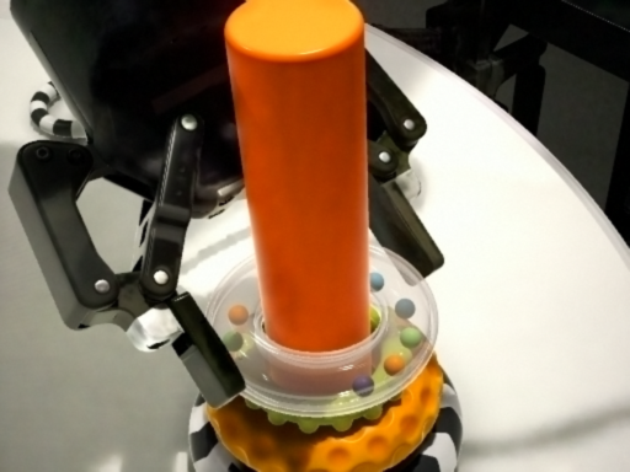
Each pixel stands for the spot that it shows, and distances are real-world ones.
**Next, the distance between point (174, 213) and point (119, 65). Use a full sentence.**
The estimated distance from point (119, 65) to point (174, 213) is 5.4 cm.

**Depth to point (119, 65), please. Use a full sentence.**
The camera sees point (119, 65) at a depth of 36.7 cm.

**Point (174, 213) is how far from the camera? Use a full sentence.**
The depth of point (174, 213) is 36.0 cm.

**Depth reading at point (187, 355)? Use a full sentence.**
The camera's distance to point (187, 355) comes out to 36.5 cm.

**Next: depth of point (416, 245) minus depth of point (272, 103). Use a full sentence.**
The range offset of point (416, 245) beyond point (272, 103) is 9.5 cm.

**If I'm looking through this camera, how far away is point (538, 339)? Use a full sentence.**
Relative to the camera, point (538, 339) sits at a depth of 47.9 cm.

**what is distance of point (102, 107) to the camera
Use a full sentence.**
In this image, the depth of point (102, 107) is roughly 37.2 cm.

